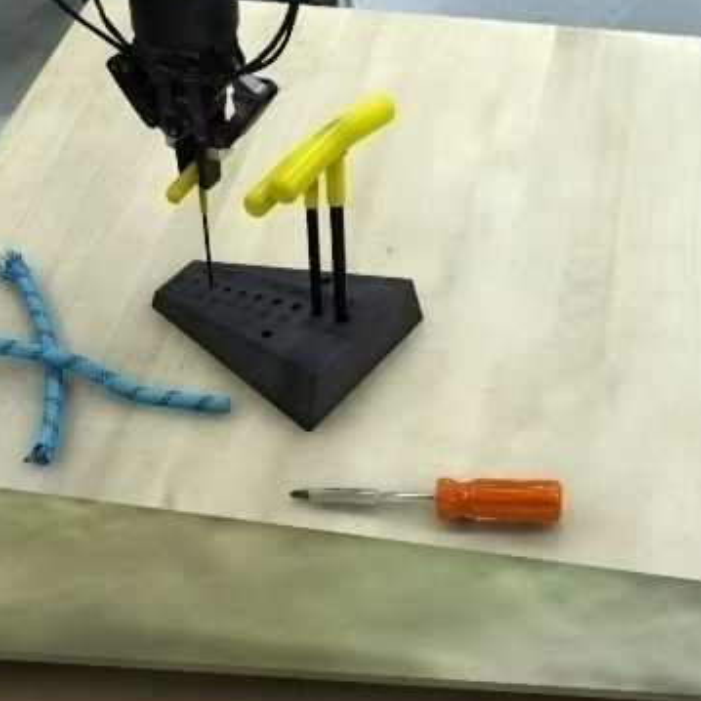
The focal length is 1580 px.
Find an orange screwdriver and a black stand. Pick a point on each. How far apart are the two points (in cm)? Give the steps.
Orange screwdriver: at (502, 500), depth ≈ 106.8 cm
Black stand: at (303, 370), depth ≈ 114.5 cm
Offset in the image plane ≈ 16.4 cm
Depth offset = 114.5 - 106.8 = 7.7 cm
Total distance = √(offset in the image plane² + depth offset²) = √(16.4² + 7.7²) = 18.1 cm
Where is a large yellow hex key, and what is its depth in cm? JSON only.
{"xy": [354, 129], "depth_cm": 108.4}
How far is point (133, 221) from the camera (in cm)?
136.0
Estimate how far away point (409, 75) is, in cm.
153.4
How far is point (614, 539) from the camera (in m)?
1.077
